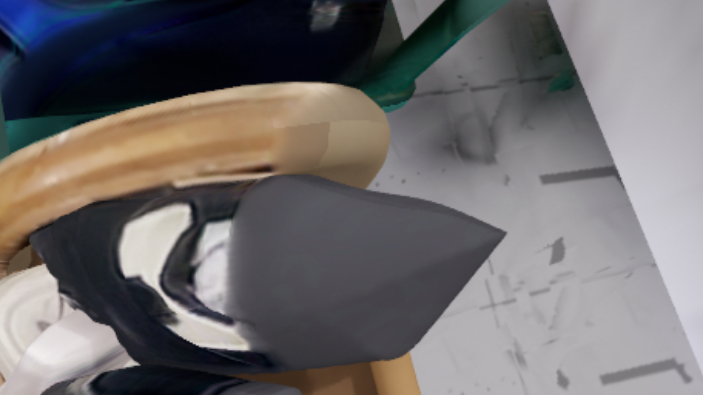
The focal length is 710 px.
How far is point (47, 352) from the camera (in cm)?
25.6
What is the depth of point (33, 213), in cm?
25.1
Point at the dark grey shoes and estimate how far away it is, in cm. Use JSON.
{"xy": [178, 297], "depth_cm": 23.4}
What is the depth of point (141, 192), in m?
0.235
